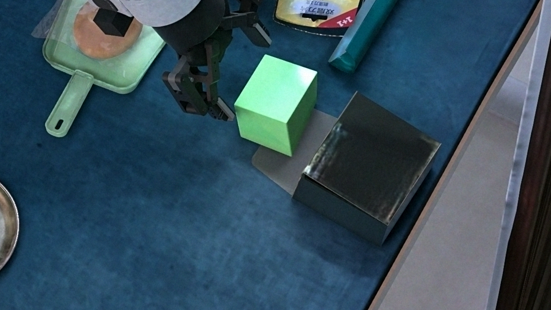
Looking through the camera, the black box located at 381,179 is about 2.2m away.
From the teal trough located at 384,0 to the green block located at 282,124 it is 0.2m.
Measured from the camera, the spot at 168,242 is 2.3m away.
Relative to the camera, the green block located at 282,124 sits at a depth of 2.3m.
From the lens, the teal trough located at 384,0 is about 2.3m away.
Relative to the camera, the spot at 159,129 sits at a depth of 2.4m.
